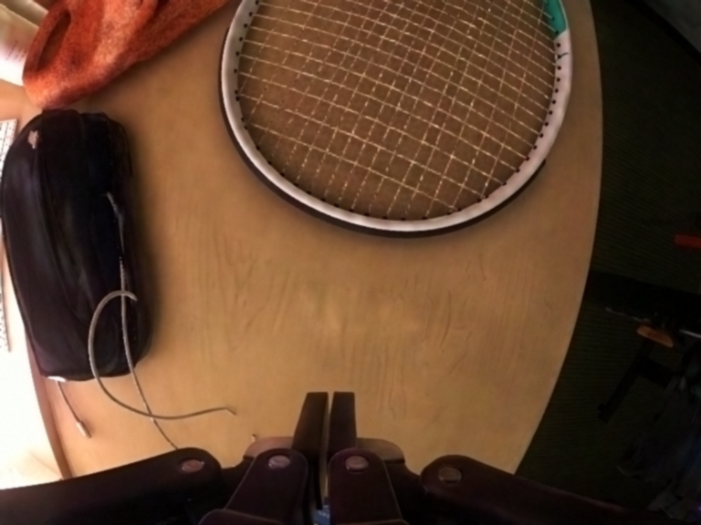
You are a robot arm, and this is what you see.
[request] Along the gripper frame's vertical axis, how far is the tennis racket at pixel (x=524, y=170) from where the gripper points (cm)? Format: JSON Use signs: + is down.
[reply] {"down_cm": -11.5}
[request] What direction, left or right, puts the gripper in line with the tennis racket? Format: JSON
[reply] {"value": "right"}
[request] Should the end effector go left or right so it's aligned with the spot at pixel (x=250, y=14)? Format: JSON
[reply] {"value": "left"}
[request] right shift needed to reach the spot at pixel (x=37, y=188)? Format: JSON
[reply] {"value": false}
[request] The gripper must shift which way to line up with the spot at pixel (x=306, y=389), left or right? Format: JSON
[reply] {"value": "left"}
